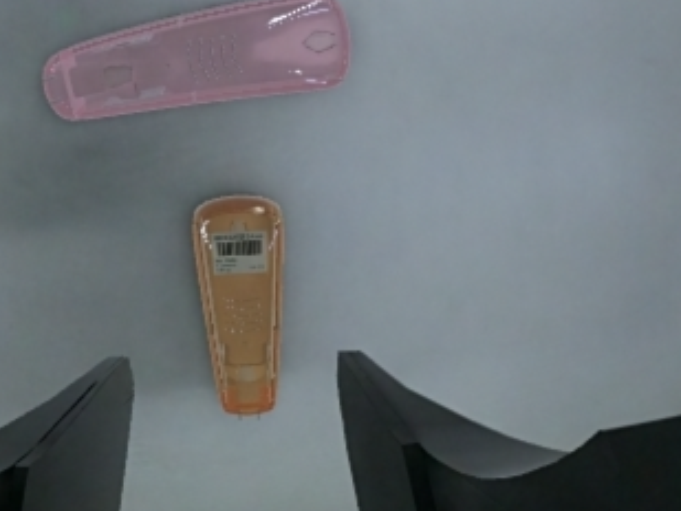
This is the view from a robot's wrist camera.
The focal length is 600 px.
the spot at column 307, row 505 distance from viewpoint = 26.8 centimeters
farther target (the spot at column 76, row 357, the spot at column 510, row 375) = the spot at column 510, row 375
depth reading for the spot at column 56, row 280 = 19.1 centimeters
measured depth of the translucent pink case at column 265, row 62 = 15.8 centimeters
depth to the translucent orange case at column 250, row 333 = 19.9 centimeters
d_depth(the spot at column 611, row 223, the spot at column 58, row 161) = 4.5 centimeters
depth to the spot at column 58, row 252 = 18.7 centimeters
